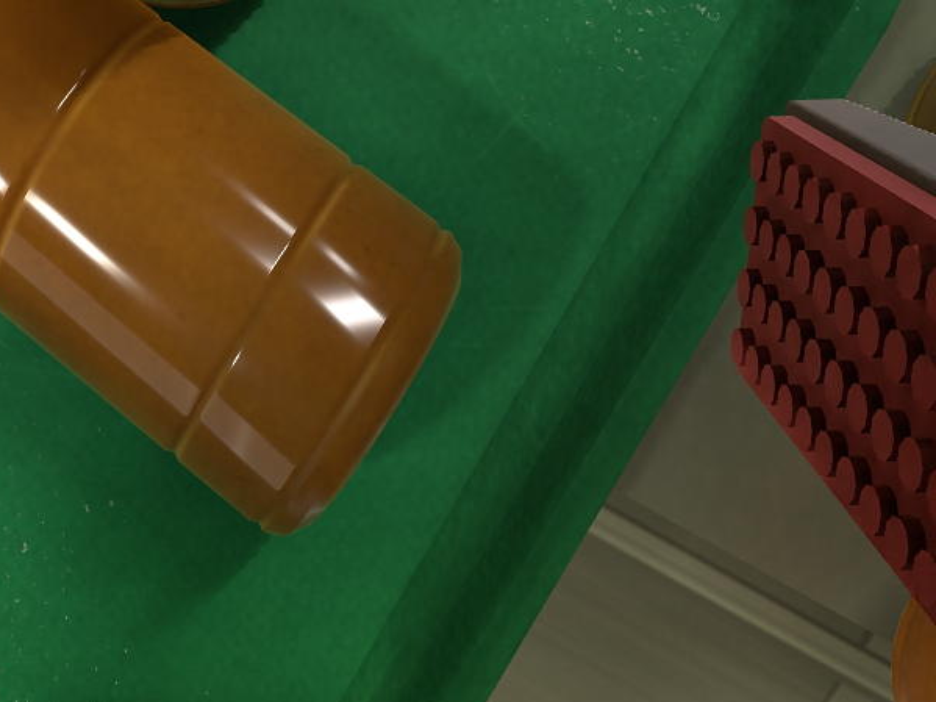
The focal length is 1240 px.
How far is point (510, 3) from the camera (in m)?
0.248
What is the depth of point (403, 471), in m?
0.259
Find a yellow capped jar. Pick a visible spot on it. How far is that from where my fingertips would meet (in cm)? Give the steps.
Where the fingertips would meet: pixel (314, 235), depth ≈ 10.6 cm
Yellow capped jar: pixel (172, 236), depth ≈ 19.7 cm
Ahead = object depth - fingertip depth = 19.7 - 10.6 = 9.1 cm
Right of the fingertips ≈ -2.4 cm
Down from the fingertips ≈ -1.0 cm
Distance = sqrt(ahead^2 + right^2 + down^2) = sqrt(9.1^2 + (-2.4)^2 + (-1.0)^2) = 9.5 cm
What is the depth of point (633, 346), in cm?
23.8
